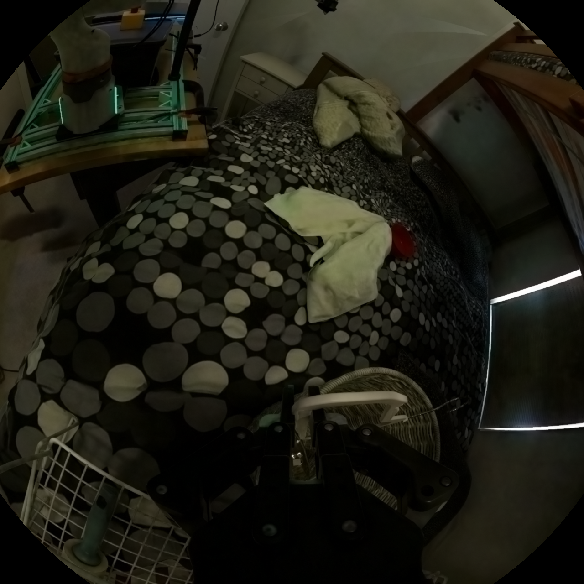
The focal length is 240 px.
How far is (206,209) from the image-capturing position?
488 mm

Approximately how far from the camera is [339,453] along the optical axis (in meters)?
0.09

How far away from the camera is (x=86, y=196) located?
494 mm

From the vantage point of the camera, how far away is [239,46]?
1.00m

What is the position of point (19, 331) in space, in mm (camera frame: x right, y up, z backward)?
(-1400, -205, -677)

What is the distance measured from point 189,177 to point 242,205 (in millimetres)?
171

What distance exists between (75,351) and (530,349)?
1.63m

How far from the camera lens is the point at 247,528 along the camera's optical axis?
0.06 metres

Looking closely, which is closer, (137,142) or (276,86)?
(137,142)

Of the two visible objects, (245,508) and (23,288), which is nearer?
(245,508)

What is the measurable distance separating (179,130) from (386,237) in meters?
0.60

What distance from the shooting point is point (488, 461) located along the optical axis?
0.66m

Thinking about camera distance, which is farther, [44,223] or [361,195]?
[44,223]

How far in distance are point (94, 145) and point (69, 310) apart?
1.298 feet

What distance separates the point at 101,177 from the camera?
466mm

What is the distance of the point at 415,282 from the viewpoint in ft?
2.45

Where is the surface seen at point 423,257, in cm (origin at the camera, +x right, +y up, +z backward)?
(47.9, 12.7, -80.0)
